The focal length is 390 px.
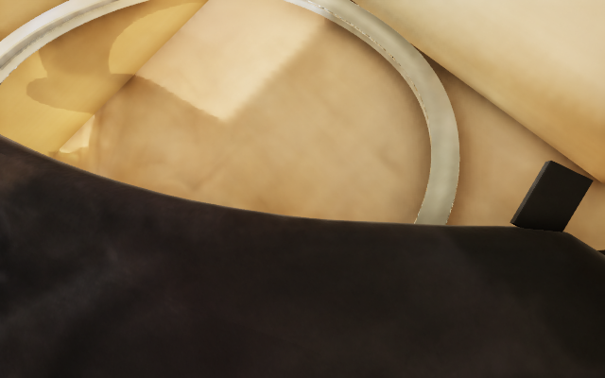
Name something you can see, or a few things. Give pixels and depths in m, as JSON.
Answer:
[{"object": "pale grey ring", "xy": [446, 180], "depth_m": 0.184}]

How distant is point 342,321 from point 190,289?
0.054 metres

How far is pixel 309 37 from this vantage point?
0.856 feet

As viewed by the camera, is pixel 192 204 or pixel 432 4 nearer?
pixel 192 204

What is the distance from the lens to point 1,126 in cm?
26.2

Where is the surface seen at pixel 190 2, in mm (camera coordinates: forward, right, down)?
(288, -82, -137)

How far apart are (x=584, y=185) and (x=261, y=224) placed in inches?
4.24

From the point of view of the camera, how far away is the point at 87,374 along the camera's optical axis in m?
0.138

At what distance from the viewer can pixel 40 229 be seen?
148 mm

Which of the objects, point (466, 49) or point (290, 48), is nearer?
point (466, 49)

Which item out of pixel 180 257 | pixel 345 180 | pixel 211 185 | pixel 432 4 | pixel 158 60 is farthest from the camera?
pixel 158 60

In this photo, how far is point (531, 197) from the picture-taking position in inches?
5.11

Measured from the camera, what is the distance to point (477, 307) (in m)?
0.119

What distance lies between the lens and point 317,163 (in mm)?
236

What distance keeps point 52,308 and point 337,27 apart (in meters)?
0.219

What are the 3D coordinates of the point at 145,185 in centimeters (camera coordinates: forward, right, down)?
(27.0, -10.8, -0.2)

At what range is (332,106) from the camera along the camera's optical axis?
243 millimetres

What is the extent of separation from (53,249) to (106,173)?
0.485 ft
